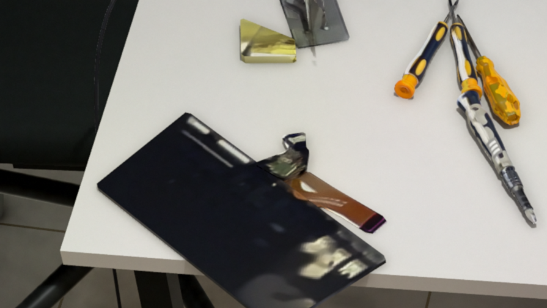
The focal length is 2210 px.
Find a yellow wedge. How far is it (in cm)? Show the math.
Location: (280, 51)
Endpoints: (240, 41), (294, 40)
Apparent size = sqrt((294 - 240)^2 + (41 - 40)^2) = 54 px
True size: about 5.0 cm
Depth = focal length * true size / apparent size = 2210 * 5.0 / 54 = 204.6 cm
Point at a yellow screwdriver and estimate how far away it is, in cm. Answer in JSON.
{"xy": [491, 81], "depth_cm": 198.9}
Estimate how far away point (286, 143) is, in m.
1.973
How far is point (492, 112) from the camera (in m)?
1.989
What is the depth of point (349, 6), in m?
2.101
